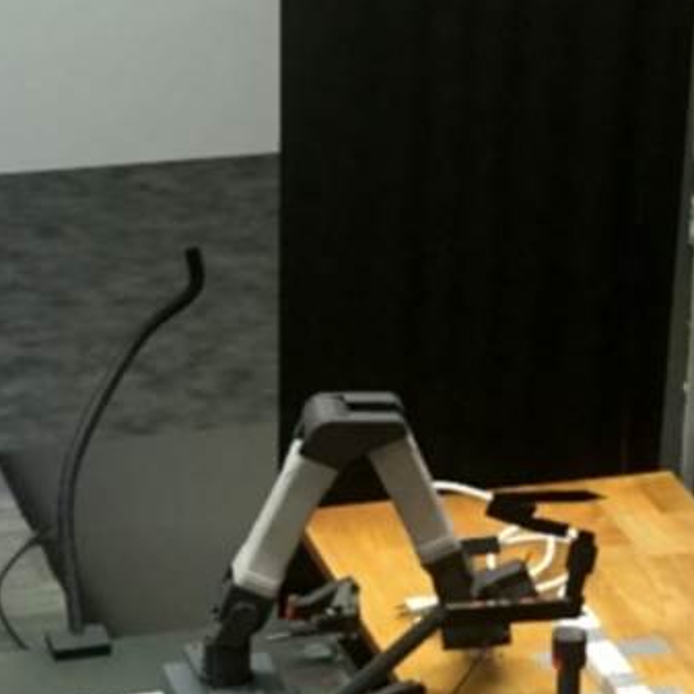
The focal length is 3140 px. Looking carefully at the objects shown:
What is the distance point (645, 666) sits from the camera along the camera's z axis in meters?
4.199

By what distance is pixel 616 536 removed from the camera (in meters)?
4.576

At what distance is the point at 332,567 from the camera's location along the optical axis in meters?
4.470

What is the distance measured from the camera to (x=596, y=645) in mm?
4194

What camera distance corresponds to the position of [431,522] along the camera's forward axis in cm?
395.9

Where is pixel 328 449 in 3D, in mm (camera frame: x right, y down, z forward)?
(-23, 128, 3887)

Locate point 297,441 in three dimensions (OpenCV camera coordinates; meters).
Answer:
(-0.062, 0.119, 3.940)

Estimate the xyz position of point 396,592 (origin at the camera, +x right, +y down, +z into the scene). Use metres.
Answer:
(0.069, 0.344, 4.399)

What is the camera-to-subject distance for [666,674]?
4.177 meters

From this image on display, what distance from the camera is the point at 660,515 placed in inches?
182.83

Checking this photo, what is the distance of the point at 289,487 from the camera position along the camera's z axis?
3923 millimetres

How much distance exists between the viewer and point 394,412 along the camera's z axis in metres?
3.904
